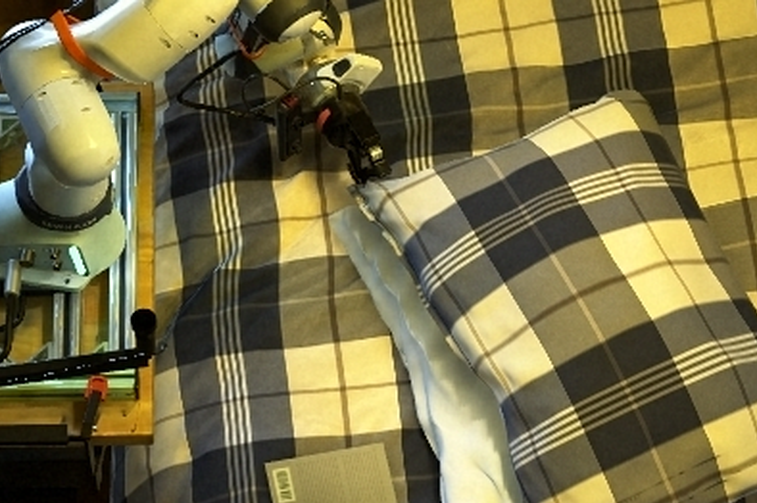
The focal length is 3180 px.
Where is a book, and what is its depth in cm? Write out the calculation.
Position in the image: (316, 479)
Endpoints: (273, 497), (389, 476)
Apparent size = √((389 − 273)² + (497 − 476)²) = 118 px
Physical size ≈ 16.8 cm
Depth = focal length × physical size ÷ apparent size = 3180 × 16.8 ÷ 118 = 452.7 cm
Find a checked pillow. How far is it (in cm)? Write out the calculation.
Position in the image: (602, 258)
Endpoints: (482, 380), (726, 256)
Apparent size = √((726 − 482)² + (380 − 256)²) = 274 px
Physical size ≈ 40.1 cm
Depth = focal length × physical size ÷ apparent size = 3180 × 40.1 ÷ 274 = 465.4 cm
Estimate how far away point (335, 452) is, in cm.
452.2
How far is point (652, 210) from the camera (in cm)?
447.2
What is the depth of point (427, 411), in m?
4.544
